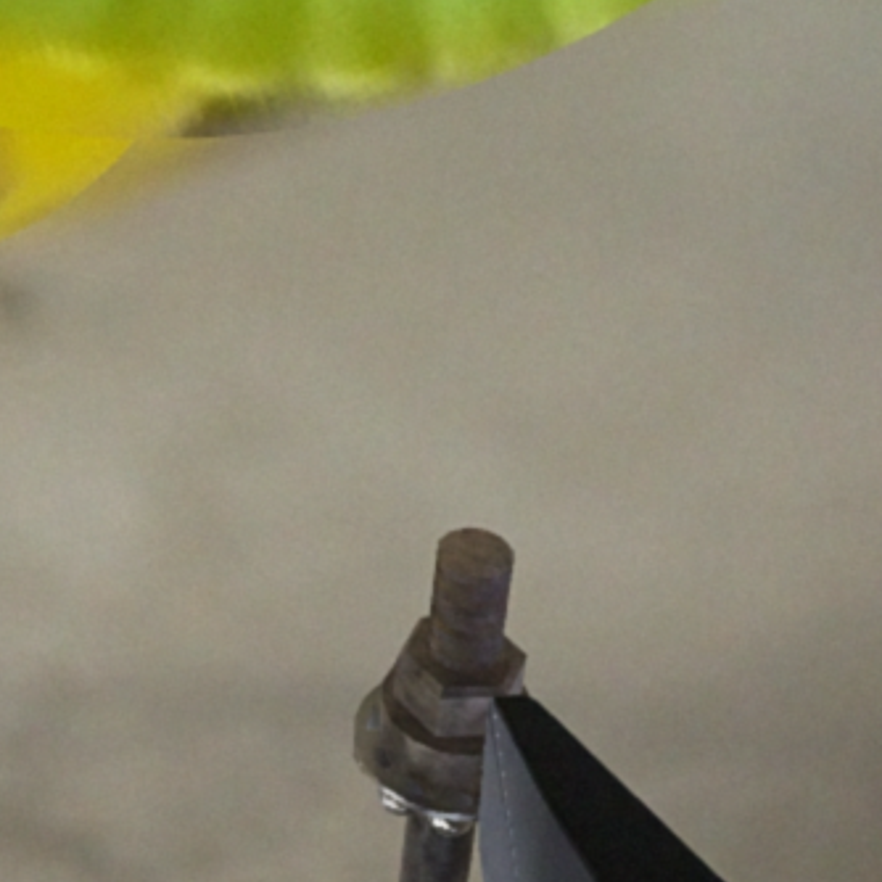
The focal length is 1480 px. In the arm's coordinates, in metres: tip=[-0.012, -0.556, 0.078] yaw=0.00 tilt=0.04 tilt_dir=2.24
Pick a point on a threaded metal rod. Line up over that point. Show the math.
Threaded metal rod: pixel (418, 711)
Where the gripper would land: (222, 294)
Gap right in the picture ≈ 0.023 m
Gap up in the picture ≈ -0.048 m
Picture right, in the arm's axes = (cos(yaw), sin(yaw)) = (cos(0.00), sin(0.00)) = (1.000, 0.000)
Picture up, in the arm's axes = (-sin(yaw), cos(yaw)) = (0.000, 1.000)
Move = gap right × picture right + gap up × picture up = 0.023 × (1.000, 0.000) + (-0.048) × (0.000, 1.000) = (0.023, -0.048) m
New position = tip + move = (-0.012, -0.556) + (0.023, -0.048) = (0.011, -0.604) m
Length of the move = √(0.023² + (-0.048)²) = 0.053 m
Already lined up (within 0.02 m)? 0.053 ≥ 0.02, so no
